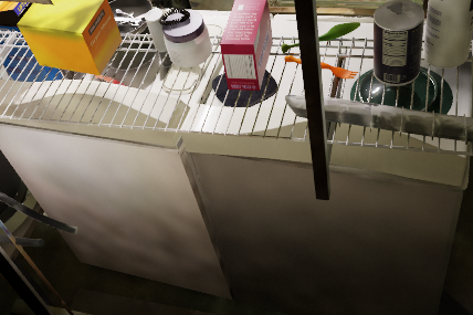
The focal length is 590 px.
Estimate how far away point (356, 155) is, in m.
1.362
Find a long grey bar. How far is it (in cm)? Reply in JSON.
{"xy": [429, 124], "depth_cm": 101.1}
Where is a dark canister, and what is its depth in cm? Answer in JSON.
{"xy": [399, 51], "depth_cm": 105.0}
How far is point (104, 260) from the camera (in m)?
2.383
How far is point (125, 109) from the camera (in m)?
1.544
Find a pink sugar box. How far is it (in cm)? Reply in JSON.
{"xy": [254, 32], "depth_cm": 112.4}
